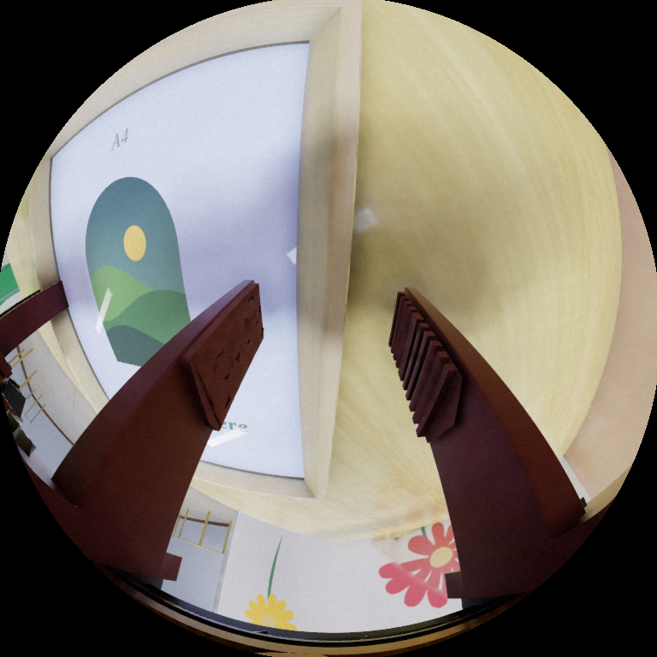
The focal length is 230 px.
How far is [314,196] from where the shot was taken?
65 mm

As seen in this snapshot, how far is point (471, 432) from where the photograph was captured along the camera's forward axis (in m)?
0.030

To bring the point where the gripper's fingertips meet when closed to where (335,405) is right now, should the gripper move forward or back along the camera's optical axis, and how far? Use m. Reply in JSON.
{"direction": "forward", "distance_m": 0.023}

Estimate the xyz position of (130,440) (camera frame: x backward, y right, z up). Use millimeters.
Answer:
(-20, -27, -15)

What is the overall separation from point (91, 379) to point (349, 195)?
0.241 m

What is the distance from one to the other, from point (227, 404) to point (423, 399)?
4.5 centimetres

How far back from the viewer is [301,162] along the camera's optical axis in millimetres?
64

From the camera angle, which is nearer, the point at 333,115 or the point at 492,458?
the point at 492,458

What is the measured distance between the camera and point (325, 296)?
0.075m

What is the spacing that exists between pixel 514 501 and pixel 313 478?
0.530 feet

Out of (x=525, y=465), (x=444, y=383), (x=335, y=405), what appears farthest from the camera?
(x=335, y=405)

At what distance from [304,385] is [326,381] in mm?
17

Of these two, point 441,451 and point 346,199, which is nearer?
point 441,451

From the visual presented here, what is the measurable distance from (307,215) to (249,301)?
0.035 meters

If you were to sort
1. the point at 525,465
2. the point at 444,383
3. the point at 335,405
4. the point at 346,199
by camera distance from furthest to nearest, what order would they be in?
the point at 335,405
the point at 346,199
the point at 444,383
the point at 525,465

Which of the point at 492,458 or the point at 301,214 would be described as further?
the point at 301,214

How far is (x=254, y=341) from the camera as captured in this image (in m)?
0.071

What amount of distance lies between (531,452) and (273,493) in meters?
0.206

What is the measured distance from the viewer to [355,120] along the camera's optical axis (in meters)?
0.048

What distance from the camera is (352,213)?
6.3 cm

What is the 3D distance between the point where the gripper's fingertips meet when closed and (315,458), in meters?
0.099

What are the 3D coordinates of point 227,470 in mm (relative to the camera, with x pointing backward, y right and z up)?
(-166, -91, -128)

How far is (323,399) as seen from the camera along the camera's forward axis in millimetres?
98

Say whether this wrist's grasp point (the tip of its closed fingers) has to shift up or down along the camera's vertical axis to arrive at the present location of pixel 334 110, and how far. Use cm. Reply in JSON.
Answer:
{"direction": "up", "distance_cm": 5.9}

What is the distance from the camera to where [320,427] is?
108 millimetres

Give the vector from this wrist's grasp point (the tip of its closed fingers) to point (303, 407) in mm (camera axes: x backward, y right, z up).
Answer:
(-38, -13, -47)

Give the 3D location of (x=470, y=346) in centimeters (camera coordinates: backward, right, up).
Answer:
(-4.1, 2.9, -0.4)
